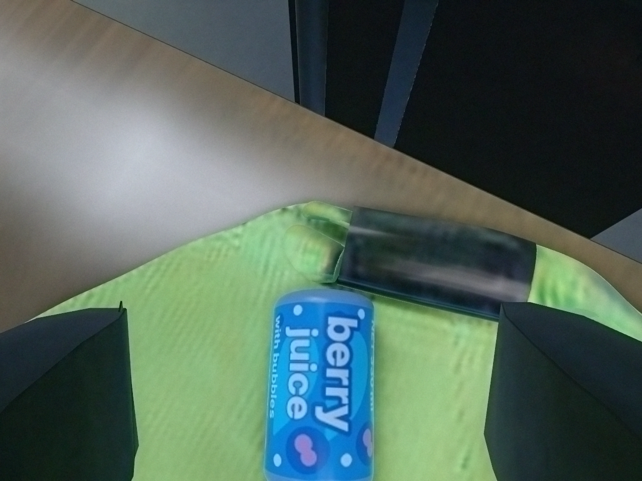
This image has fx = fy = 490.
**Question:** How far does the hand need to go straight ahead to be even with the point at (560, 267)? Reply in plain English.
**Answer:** The approach depth from the fingertips to the point at (560, 267) is about 1.5 inches.

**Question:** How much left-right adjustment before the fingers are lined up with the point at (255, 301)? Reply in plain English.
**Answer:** Compared with the fingertips, the point at (255, 301) sits off to the side by 0.6 inches left.

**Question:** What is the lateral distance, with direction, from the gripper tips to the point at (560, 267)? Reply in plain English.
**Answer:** To be in line with the point at (560, 267), the fingertips should slide 2.2 inches right.

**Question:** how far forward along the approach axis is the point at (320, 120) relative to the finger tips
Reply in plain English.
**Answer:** Along where the gripper points, the separation between its tips and the point at (320, 120) is 2.7 inches.

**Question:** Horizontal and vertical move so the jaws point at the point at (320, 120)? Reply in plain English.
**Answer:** The horizontal and vertical correction to target the point at (320, 120) is 0.0 inches right and 1.6 inches up.

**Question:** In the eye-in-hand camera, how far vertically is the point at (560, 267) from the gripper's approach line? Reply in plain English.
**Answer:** Seen from the wrist camera, the point at (560, 267) sits off the gripper axis vertically, at 0.3 inches up.

